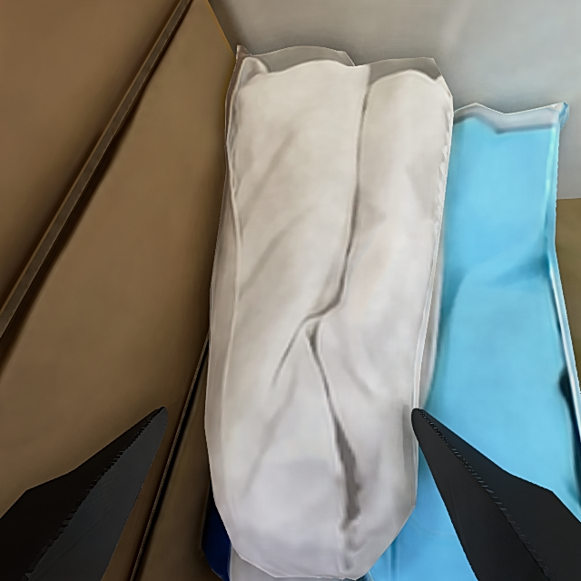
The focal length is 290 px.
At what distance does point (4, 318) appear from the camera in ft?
0.246

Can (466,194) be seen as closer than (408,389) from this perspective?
No

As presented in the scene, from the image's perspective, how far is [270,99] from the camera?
0.455ft

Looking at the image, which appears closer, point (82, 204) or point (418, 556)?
point (82, 204)

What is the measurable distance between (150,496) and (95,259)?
0.095m

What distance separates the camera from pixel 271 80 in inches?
5.57

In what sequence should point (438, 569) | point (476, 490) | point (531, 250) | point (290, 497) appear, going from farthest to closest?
point (531, 250)
point (438, 569)
point (290, 497)
point (476, 490)

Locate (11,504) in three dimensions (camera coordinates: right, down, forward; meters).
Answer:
(-0.073, 0.056, 0.076)

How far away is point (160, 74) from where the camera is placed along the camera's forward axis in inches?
4.34

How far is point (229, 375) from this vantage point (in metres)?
0.110

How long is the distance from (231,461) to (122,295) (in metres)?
0.068

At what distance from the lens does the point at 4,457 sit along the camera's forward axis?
7.4 centimetres

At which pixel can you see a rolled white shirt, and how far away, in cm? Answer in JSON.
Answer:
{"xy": [340, 456], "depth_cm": 8.7}

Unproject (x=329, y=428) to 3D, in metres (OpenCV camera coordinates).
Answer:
(0.012, 0.044, 0.092)

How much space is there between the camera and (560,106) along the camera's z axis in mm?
148

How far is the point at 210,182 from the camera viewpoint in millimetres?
138

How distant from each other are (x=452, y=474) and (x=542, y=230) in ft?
0.436

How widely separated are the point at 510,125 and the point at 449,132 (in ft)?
0.157
